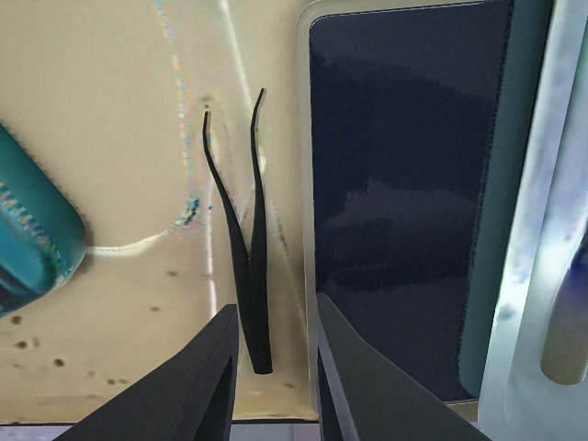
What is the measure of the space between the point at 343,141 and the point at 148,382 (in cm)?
8.6

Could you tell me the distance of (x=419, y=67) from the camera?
5.06 inches

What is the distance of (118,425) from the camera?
71 mm

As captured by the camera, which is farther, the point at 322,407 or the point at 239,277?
the point at 239,277

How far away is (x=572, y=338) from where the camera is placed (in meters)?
0.17

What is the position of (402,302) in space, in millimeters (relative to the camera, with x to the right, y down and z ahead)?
(39, 30, 168)

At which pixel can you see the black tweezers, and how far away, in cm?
(254, 313), 17.7 cm

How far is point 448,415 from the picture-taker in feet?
0.22

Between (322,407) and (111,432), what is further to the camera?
(322,407)

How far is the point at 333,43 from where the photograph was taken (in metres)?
0.12

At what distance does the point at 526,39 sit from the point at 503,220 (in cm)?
5.6

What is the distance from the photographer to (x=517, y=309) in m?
0.15

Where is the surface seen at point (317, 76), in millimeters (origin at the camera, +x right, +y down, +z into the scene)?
(7, -40, 130)

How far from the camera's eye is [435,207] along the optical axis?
0.491ft

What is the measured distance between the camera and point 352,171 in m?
0.14

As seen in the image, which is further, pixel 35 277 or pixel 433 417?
pixel 35 277

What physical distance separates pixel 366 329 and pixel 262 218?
0.06m

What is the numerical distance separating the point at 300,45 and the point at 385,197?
0.05 metres
